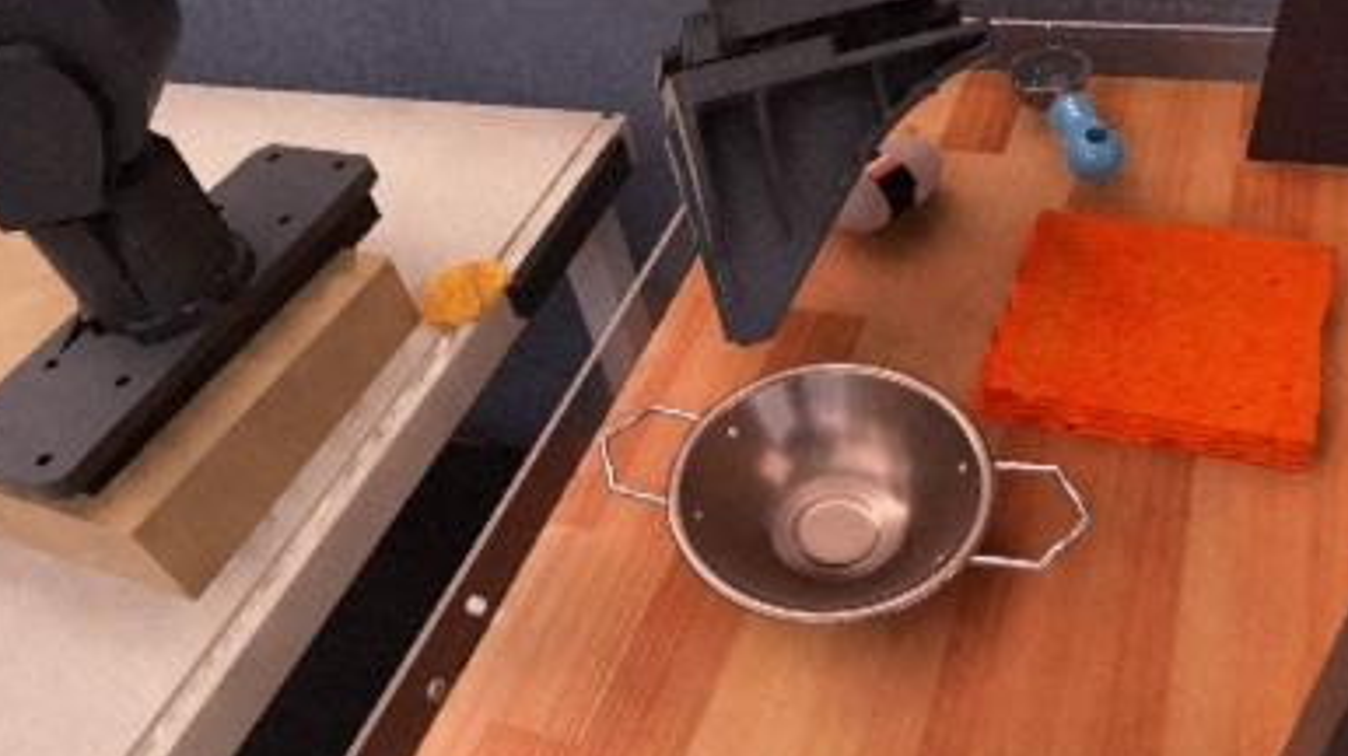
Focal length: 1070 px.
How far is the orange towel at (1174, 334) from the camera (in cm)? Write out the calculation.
Real size ~ 10.7 cm
Edges: (1005, 306), (1322, 360)
Size in pixels = sqrt((1322 - 1005)**2 + (360 - 306)**2) = 322 px
Depth = focal length * real size / size in pixels = 1070 * 10.7 / 322 = 35.6 cm
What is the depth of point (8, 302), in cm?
48.7
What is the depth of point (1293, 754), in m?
0.130
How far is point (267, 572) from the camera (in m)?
0.422
